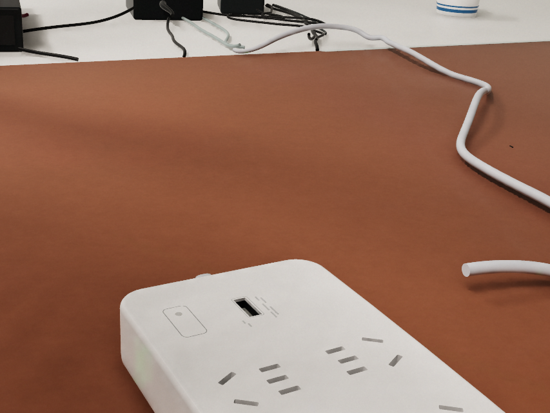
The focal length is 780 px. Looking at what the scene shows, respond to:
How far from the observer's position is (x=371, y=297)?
354mm

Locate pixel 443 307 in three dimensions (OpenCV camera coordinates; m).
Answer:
(0.076, 0.045, 0.350)

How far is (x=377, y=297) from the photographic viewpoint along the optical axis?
35.5 cm

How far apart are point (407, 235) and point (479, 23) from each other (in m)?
0.816

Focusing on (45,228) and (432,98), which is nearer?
(45,228)

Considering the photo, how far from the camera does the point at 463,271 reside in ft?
1.181

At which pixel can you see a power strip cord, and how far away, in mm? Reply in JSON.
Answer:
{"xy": [500, 178], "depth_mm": 494}

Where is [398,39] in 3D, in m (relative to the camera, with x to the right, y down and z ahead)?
(0.157, -0.213, 0.990)

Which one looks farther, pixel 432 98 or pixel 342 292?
pixel 432 98

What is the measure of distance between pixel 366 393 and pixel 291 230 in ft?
0.596

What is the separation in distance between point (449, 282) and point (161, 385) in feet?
0.565

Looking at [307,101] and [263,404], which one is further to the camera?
[307,101]

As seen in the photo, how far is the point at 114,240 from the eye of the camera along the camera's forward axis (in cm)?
39.3

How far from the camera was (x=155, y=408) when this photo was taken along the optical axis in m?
0.262

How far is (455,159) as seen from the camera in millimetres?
547

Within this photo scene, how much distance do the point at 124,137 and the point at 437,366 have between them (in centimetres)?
34.4

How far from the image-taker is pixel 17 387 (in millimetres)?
277

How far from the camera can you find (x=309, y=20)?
1.085m
